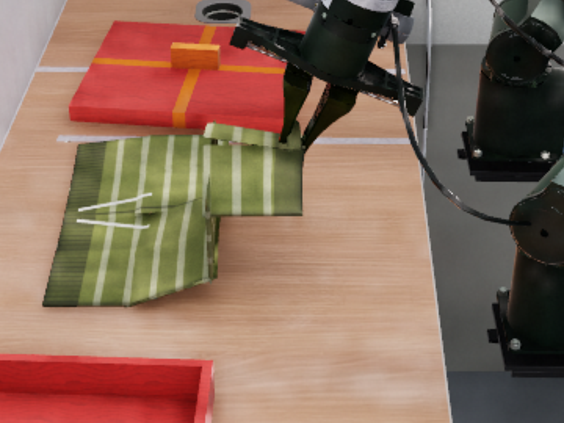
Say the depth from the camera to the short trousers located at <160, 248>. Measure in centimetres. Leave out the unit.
106.3
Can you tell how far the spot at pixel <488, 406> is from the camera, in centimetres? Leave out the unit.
195.9
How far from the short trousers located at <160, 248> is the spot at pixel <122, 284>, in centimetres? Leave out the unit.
5.1
